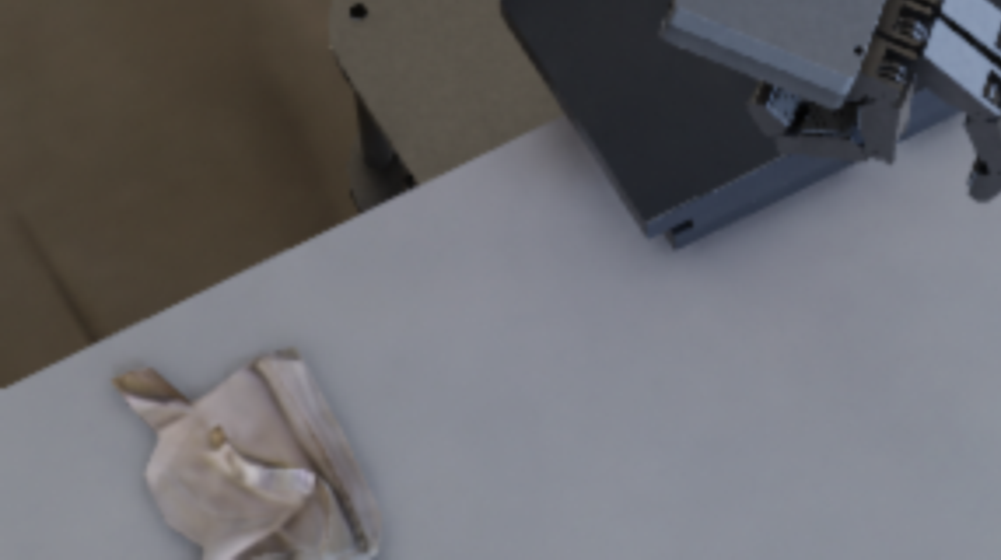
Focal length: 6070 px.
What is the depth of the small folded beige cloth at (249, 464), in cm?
331.1
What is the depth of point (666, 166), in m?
3.415
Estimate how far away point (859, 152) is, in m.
3.172
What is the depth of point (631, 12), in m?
3.475
